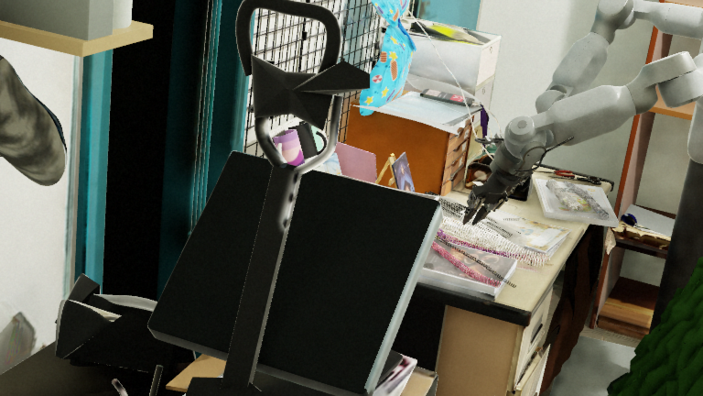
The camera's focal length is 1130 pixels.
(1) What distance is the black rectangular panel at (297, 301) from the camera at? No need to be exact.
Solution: 1.8 metres
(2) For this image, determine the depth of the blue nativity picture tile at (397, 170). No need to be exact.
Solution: 3.0 metres
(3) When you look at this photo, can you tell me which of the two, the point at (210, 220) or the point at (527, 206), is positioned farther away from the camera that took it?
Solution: the point at (527, 206)
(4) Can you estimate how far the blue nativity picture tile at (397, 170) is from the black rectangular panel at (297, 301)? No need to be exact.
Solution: 1.3 metres
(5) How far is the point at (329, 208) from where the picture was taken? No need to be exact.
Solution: 1.8 metres
